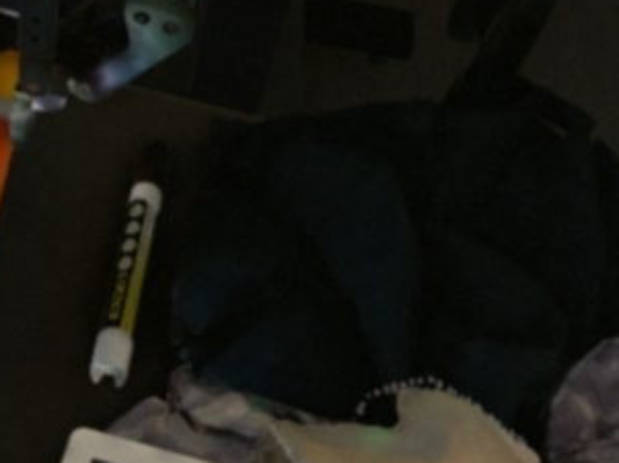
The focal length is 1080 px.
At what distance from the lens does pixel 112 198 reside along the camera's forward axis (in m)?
0.493

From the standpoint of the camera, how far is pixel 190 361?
44.6cm

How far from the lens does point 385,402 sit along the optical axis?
45.6 centimetres

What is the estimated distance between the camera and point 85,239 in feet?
1.561

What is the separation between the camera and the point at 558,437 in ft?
1.498

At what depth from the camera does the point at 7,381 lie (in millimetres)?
427

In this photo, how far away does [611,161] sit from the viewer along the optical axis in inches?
22.46

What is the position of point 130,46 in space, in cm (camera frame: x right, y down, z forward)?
(-6.1, -6.3, 36.4)

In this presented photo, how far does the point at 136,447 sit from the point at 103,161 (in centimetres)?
16.5

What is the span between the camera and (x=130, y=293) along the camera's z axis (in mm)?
453

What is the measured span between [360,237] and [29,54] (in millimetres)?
154

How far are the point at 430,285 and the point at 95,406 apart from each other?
14.8cm

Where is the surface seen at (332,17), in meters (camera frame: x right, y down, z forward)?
(0.031, -0.303, 1.551)

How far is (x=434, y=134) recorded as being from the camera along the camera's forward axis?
0.499m

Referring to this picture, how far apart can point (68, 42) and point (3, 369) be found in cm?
13.7

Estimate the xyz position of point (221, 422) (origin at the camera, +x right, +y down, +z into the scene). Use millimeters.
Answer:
(-34, 73, 410)

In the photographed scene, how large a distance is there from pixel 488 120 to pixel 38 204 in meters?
0.210
